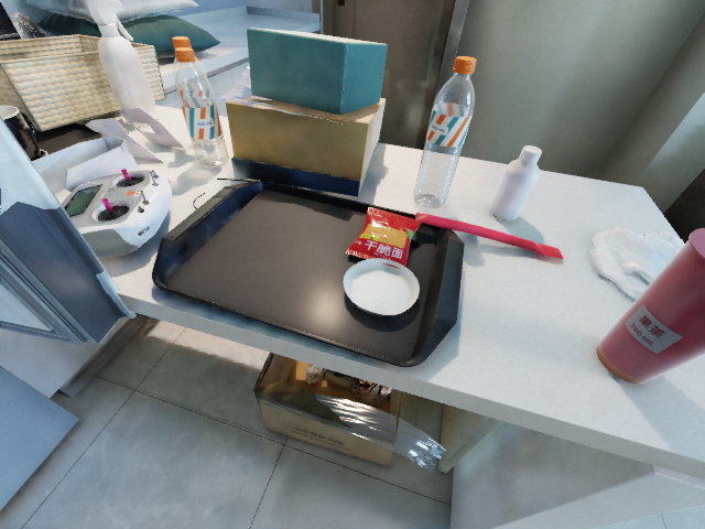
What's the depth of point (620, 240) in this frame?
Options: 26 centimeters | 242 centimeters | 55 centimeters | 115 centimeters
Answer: 55 centimeters
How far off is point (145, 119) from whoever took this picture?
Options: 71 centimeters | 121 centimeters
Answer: 71 centimeters
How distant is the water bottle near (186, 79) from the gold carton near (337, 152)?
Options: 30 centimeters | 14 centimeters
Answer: 30 centimeters
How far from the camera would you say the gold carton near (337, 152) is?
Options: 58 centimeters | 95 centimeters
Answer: 58 centimeters
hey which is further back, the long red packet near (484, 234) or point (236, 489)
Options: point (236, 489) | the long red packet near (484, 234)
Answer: point (236, 489)
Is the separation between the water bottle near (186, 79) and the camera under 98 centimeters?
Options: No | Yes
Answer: Yes
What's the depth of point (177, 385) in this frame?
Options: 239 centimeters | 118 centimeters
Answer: 118 centimeters
